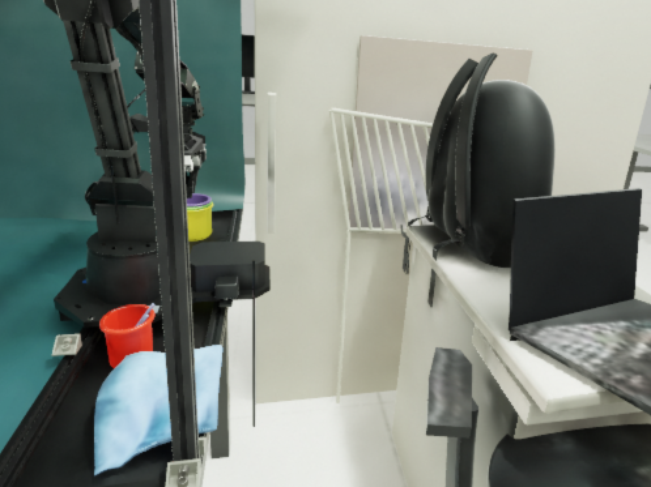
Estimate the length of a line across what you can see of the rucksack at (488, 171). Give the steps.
Actual span ≈ 38.7 cm
Endpoints: (468, 253), (511, 81)
Span in pixels = √((511 - 468)² + (253 - 81)²) = 177 px
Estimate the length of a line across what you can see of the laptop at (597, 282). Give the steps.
Actual span ≈ 31.4 cm
Endpoints: (590, 192), (607, 390)
Span in pixels = √((607 - 590)² + (390 - 192)²) = 199 px
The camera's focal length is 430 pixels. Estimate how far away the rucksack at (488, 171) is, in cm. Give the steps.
Depth = focal length · actual span / span in pixels = 430 · 38.7 / 177 = 94.0 cm
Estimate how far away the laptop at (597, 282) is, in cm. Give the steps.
Depth = focal length · actual span / span in pixels = 430 · 31.4 / 199 = 67.8 cm
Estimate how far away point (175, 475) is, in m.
0.400
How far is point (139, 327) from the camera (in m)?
0.535
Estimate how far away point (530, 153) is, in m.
0.860
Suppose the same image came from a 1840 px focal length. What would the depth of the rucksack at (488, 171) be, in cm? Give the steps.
Depth = focal length · actual span / span in pixels = 1840 · 38.7 / 177 = 402.3 cm
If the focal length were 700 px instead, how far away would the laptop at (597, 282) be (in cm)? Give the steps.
Depth = focal length · actual span / span in pixels = 700 · 31.4 / 199 = 110.5 cm
